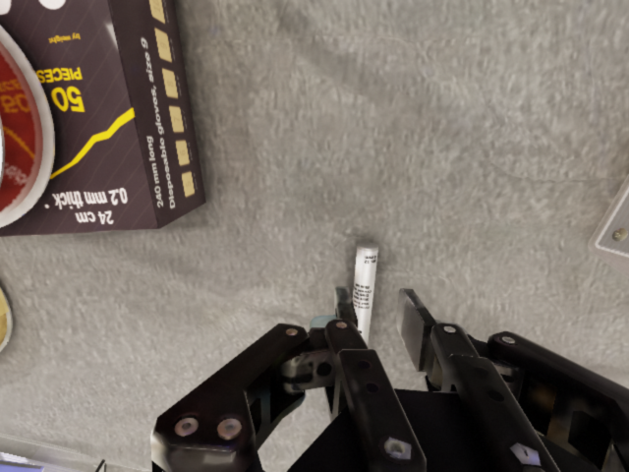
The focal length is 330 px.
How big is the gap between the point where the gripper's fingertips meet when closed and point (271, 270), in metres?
0.077

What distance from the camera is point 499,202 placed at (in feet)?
0.652

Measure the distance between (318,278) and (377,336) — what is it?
61 millimetres

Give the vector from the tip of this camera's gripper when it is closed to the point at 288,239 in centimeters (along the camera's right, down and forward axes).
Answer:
(-4.7, -3.4, 4.2)

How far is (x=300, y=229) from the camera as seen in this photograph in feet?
0.678

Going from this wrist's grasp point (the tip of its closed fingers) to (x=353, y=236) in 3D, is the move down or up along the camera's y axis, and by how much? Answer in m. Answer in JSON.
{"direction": "up", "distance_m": 0.036}

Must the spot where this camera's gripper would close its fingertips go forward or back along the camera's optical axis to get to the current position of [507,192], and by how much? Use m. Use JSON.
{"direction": "forward", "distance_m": 0.029}

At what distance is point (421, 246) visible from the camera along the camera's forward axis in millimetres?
208

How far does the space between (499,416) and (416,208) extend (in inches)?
5.52

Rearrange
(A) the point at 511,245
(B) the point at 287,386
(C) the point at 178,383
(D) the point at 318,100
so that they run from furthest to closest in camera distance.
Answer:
(C) the point at 178,383 > (A) the point at 511,245 > (D) the point at 318,100 > (B) the point at 287,386

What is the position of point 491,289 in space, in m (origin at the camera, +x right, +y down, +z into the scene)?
(0.118, 0.035, 0.218)

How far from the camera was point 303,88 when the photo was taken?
18.1cm

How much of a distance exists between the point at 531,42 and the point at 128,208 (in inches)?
8.61

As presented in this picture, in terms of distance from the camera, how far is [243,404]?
0.081 metres

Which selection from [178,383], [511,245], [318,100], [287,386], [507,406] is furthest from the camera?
[178,383]

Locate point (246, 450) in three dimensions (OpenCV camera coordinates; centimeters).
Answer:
(-1.5, 4.7, 7.1)

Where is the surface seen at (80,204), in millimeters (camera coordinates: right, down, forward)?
(-106, -15, 145)

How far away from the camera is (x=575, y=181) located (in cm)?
19.4

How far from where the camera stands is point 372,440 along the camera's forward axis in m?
0.067

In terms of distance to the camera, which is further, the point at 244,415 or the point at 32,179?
the point at 32,179

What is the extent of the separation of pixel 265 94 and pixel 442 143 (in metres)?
0.105

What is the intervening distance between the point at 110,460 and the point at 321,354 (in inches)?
10.48

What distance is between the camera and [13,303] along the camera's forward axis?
0.226 meters

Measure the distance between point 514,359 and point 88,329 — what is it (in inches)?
10.30

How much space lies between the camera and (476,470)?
0.068 metres

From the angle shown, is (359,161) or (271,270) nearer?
(359,161)
